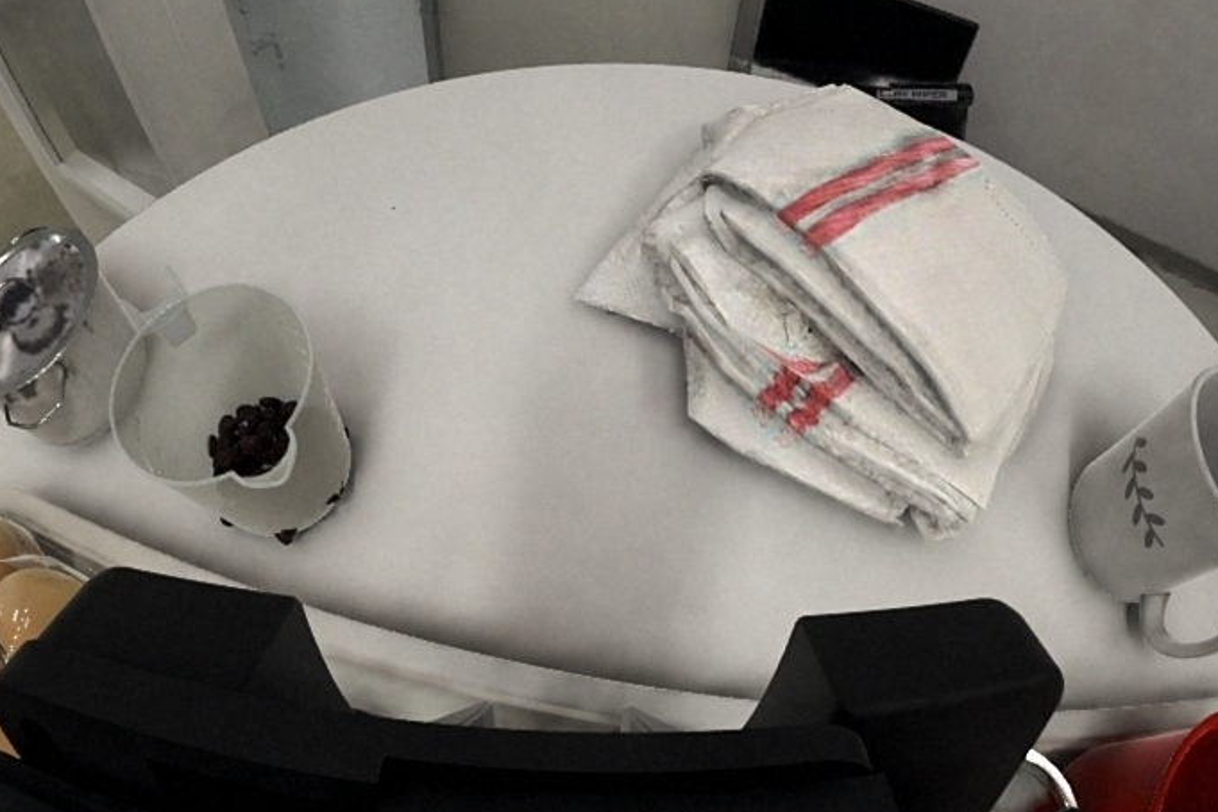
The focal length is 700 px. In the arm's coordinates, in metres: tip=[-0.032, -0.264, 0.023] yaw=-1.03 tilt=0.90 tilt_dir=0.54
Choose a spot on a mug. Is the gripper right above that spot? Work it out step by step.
Mug: pixel (1158, 515)
Spot straight below the gripper: (560, 727)
Error right in the picture ≈ 0.245 m
Error up in the picture ≈ 0.053 m
Picture right, in the arm's axes = (cos(yaw), sin(yaw)) = (cos(-1.03), sin(-1.03)) = (0.515, -0.857)
Picture up, in the arm's axes = (-sin(yaw), cos(yaw)) = (0.857, 0.515)
Move = error right × picture right + error up × picture up = 0.245 × (0.515, -0.857) + 0.053 × (0.857, 0.515) = (0.172, -0.183) m
Goal = tip + move = (-0.032, -0.264) + (0.172, -0.183) = (0.140, -0.447) m
Length of the move = √(0.172² + (-0.183)²) = 0.251 m
Lined up (within 0.02 m)? 0.251 ≥ 0.02, so no
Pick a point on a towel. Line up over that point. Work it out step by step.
Towel: pixel (904, 315)
Spot straight below the gripper: (560, 727)
Error right in the picture ≈ 0.124 m
Error up in the picture ≈ 0.136 m
Picture right, in the arm's axes = (cos(yaw), sin(yaw)) = (cos(-1.03), sin(-1.03)) = (0.515, -0.857)
Picture up, in the arm's axes = (-sin(yaw), cos(yaw)) = (0.857, 0.515)
Move = error right × picture right + error up × picture up = 0.124 × (0.515, -0.857) + 0.136 × (0.857, 0.515) = (0.180, -0.036) m
Goal = tip + move = (-0.032, -0.264) + (0.180, -0.036) = (0.148, -0.300) m
Length of the move = √(0.180² + (-0.036)²) = 0.184 m
Already lined up (within 0.02 m)? 0.184 ≥ 0.02, so no
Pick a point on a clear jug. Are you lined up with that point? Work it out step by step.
Clear jug: pixel (251, 360)
Spot straight below the gripper: (560, 727)
Error right in the picture ≈ -0.139 m
Error up in the picture ≈ 0.136 m
Picture right, in the arm's axes = (cos(yaw), sin(yaw)) = (cos(-1.03), sin(-1.03)) = (0.515, -0.857)
Picture up, in the arm's axes = (-sin(yaw), cos(yaw)) = (0.857, 0.515)
Move = error right × picture right + error up × picture up = -0.139 × (0.515, -0.857) + 0.136 × (0.857, 0.515) = (0.045, 0.189) m
Goal = tip + move = (-0.032, -0.264) + (0.045, 0.189) = (0.013, -0.075) m
Length of the move = √(0.045² + 0.189²) = 0.194 m
Lined up (within 0.02 m)? 0.194 ≥ 0.02, so no
